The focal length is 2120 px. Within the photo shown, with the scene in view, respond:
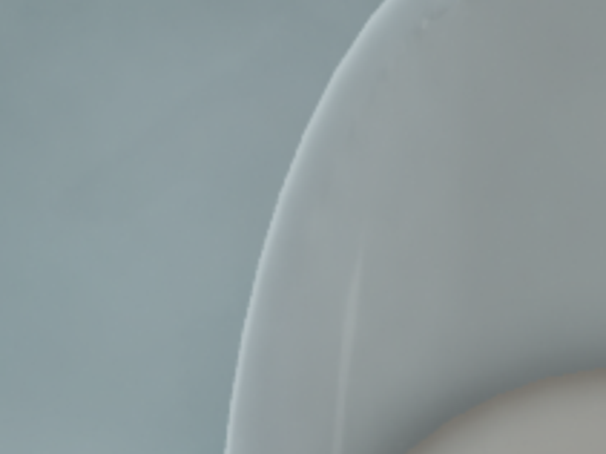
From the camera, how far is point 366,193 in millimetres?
96

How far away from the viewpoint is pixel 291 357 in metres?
0.097

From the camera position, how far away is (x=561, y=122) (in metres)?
0.094

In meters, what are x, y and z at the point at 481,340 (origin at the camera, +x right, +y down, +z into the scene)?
(0.008, 0.005, 0.094)

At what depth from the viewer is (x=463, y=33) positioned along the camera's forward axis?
9.5 cm

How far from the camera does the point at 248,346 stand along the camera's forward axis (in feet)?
0.331

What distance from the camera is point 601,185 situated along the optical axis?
94mm

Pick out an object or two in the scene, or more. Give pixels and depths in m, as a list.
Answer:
- bottle (570,124): 0.094 m

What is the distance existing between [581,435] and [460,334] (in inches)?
0.49

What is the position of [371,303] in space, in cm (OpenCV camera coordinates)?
(0.3, 0.3, 9.5)

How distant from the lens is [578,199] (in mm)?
94

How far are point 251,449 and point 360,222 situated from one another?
0.040 ft

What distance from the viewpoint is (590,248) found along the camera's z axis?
9.4cm
